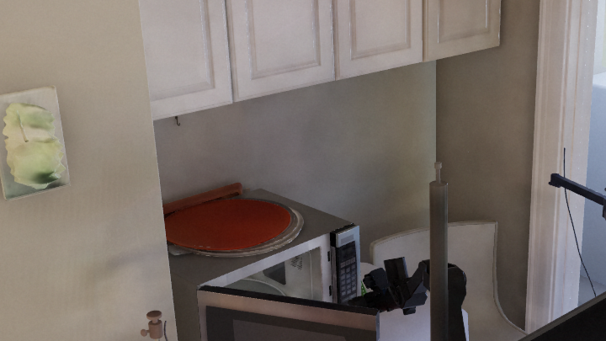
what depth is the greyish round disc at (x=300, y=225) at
2.43 metres
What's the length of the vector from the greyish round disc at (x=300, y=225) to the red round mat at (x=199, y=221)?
0.30 metres
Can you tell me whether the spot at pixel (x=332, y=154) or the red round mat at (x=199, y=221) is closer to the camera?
the red round mat at (x=199, y=221)
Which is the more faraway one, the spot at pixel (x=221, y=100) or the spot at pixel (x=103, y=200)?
the spot at pixel (x=221, y=100)
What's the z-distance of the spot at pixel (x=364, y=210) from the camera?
3.12 metres
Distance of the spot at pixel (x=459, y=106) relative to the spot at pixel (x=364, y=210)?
0.51 metres
